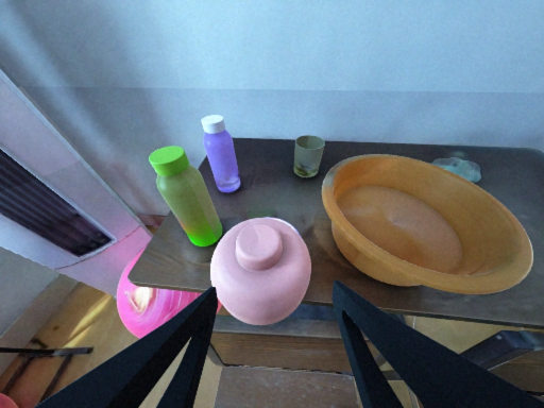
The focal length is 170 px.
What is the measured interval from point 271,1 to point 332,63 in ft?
0.764

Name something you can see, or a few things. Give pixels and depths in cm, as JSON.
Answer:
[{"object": "green bottle", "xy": [208, 230], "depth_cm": 34.7}, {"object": "lilac water bottle", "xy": [216, 150], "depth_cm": 39.5}, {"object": "black metal stand", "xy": [69, 353], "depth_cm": 83.0}, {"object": "green tumbler", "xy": [306, 151], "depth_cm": 46.9}, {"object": "orange container", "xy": [462, 252], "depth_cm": 30.7}]

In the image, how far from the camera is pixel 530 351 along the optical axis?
0.269 metres

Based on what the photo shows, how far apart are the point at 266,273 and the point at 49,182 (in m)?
0.813

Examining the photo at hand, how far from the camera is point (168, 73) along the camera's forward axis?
62.0 cm

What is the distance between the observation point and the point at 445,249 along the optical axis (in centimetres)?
31.2

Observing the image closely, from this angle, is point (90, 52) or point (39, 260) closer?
point (90, 52)

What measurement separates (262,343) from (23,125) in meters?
0.818

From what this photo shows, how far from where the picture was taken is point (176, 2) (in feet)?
1.616

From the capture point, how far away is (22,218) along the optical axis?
552 millimetres

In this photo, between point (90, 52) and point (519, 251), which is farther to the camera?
point (90, 52)

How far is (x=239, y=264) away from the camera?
158 mm

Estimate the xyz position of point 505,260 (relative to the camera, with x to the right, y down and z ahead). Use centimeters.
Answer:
(31.0, 7.6, 23.2)

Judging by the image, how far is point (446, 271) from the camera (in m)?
0.285

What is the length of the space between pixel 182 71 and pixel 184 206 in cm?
59.7

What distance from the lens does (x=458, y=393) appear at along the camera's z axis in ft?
0.121

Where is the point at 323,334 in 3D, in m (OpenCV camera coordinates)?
(0.083, 0.210, 0.280)
